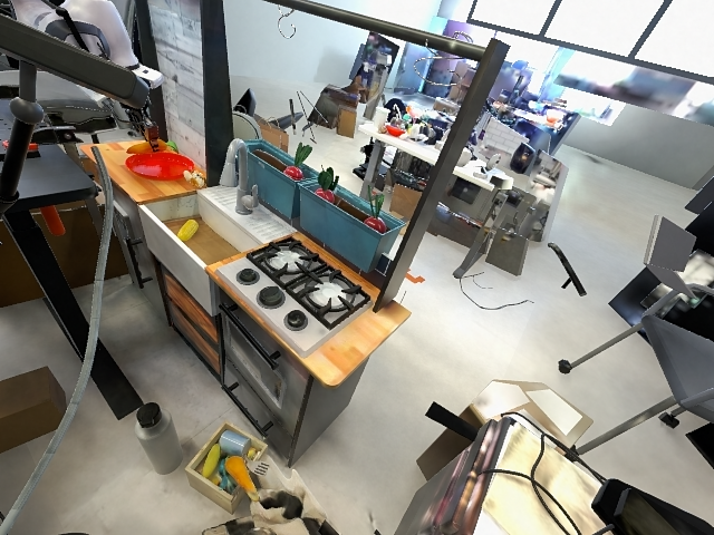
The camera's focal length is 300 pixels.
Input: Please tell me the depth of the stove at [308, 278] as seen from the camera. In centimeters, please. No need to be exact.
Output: 68 cm
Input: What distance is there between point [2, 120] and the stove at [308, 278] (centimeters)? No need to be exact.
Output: 69 cm
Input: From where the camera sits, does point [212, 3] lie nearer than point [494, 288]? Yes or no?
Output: yes
